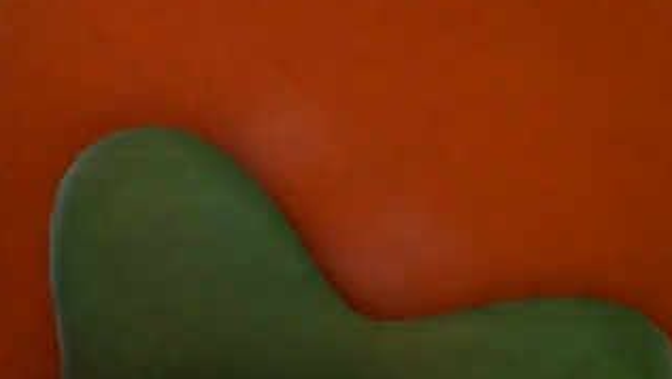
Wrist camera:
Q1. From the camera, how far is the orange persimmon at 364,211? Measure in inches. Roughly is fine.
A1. 4 in

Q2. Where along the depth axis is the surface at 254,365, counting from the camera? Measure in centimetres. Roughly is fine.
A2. 11 cm

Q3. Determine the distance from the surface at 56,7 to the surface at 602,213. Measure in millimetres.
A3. 38 mm

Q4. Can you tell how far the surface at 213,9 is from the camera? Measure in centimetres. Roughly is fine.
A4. 11 cm

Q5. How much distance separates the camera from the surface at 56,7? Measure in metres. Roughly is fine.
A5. 0.12 m

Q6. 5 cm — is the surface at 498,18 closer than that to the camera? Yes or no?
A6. no

